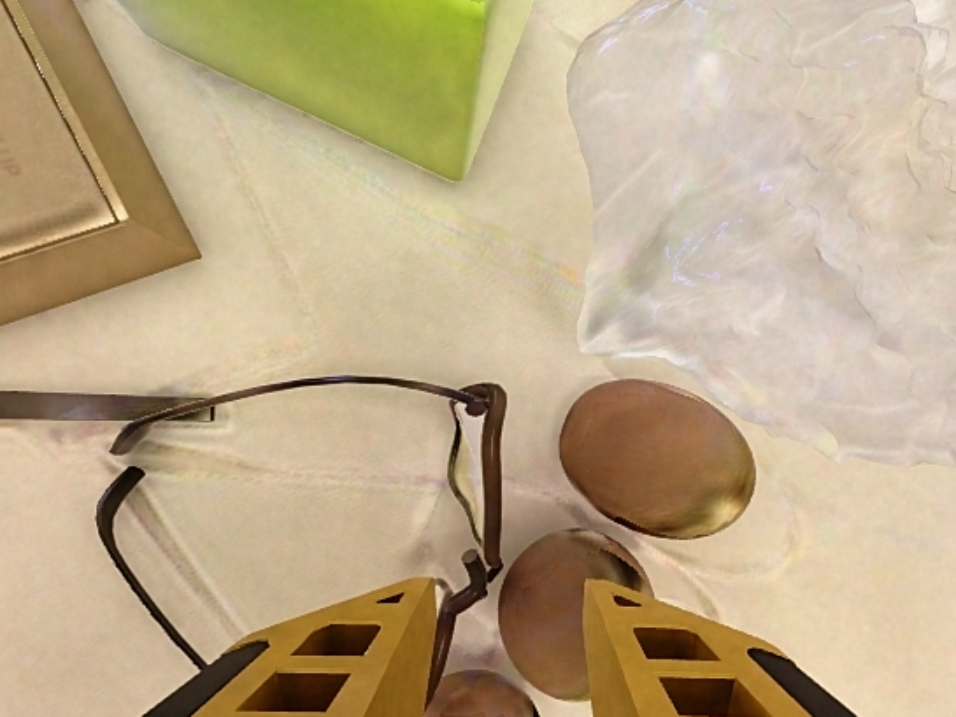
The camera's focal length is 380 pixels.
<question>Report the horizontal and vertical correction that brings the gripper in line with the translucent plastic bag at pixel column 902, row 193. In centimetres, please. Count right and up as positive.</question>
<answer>+13.0, +9.6</answer>
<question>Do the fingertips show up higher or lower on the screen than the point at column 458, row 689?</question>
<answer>higher</answer>
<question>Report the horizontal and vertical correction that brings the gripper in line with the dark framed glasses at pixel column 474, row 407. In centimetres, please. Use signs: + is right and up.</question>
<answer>-1.3, +2.9</answer>
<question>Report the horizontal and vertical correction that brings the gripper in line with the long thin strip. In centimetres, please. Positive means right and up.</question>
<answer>-16.4, +2.8</answer>
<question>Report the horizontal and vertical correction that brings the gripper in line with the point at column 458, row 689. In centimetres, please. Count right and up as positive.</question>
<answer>-2.0, -8.1</answer>
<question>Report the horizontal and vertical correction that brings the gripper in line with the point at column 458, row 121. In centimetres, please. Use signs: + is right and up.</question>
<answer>-1.8, +11.6</answer>
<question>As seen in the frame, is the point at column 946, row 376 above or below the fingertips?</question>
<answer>above</answer>
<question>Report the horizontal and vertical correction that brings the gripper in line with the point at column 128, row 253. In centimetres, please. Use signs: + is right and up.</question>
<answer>-12.5, +7.7</answer>
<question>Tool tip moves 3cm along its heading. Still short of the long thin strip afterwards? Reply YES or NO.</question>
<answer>YES</answer>
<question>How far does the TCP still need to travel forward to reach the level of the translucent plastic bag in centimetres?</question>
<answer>7.5</answer>
